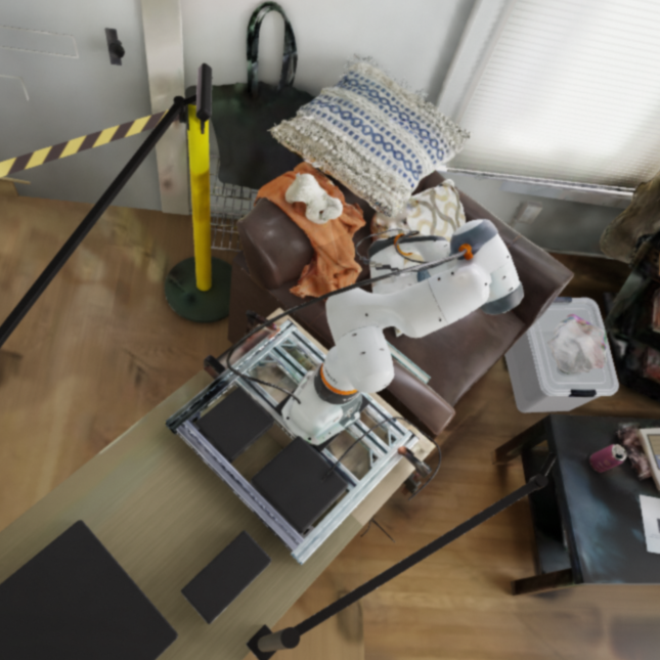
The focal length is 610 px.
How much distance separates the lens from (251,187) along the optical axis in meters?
2.46

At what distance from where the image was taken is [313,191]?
181.1cm

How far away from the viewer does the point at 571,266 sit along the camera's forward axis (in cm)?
311.5

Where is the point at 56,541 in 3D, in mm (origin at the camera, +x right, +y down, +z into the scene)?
(-636, 493, 1375)

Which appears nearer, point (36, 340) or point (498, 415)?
point (36, 340)

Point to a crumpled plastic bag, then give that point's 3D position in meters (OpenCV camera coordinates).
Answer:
(570, 338), at (0.942, 0.034, 2.410)

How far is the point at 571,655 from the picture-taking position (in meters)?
2.18

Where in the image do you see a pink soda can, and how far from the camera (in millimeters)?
(616, 452), 1966 millimeters

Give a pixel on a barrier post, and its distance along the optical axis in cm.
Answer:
[206, 301], 259.3 cm

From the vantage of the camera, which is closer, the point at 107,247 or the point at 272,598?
the point at 272,598

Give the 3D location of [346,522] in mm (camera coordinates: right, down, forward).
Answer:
(42, 493, 1539)

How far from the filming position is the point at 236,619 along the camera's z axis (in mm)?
1384

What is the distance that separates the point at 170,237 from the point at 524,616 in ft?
7.03

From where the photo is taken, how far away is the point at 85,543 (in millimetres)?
1384

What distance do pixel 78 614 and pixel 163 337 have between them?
136.0 centimetres

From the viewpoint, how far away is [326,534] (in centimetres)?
147.8

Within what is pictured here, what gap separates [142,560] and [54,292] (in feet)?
4.95

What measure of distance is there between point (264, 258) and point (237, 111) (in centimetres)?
73.1

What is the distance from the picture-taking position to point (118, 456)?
1.52 m

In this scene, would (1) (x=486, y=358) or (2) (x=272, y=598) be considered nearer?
(2) (x=272, y=598)
